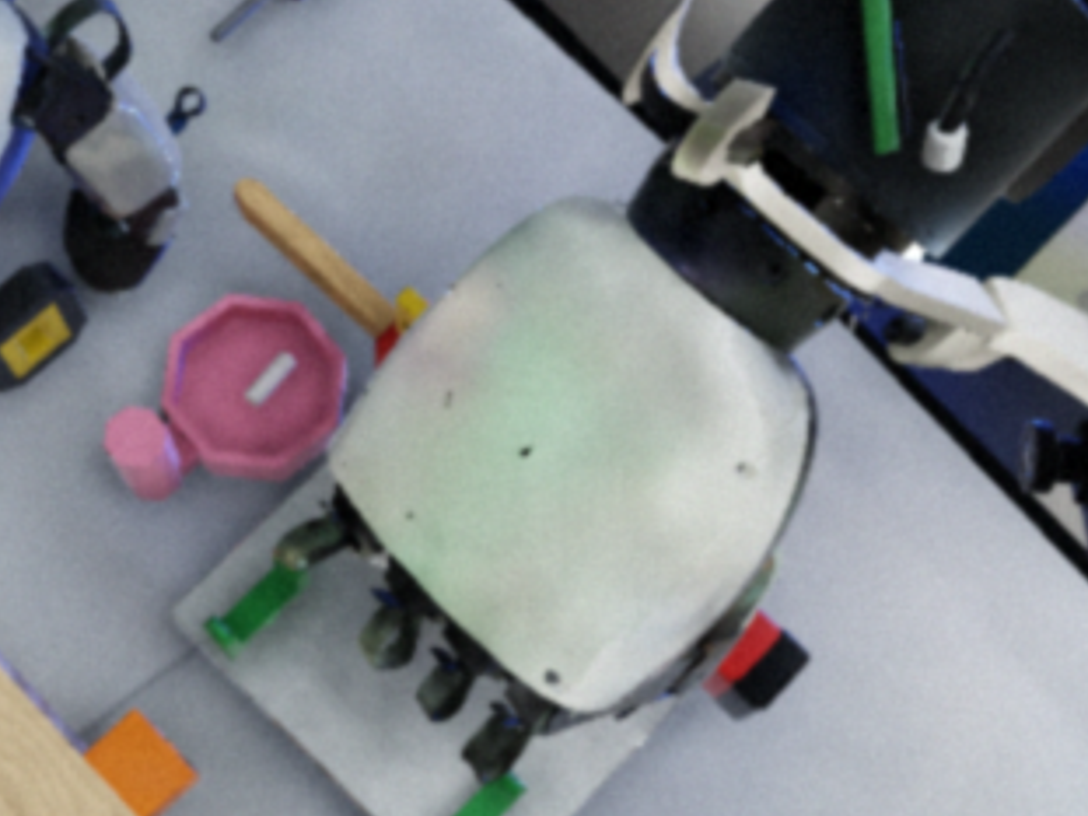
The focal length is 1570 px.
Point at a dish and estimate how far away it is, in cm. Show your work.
Pixel: (236, 348)
Endpoints: (130, 484), (324, 332)
Size in pixels = sqrt((324 - 130)**2 + (484 - 332)**2) = 246 px
True size ~ 7.9 cm
Distance = focal length * true size / size in pixels = 1570 * 7.9 / 246 = 50.4 cm
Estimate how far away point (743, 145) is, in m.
0.271
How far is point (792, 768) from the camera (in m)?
0.499
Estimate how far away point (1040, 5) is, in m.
0.271
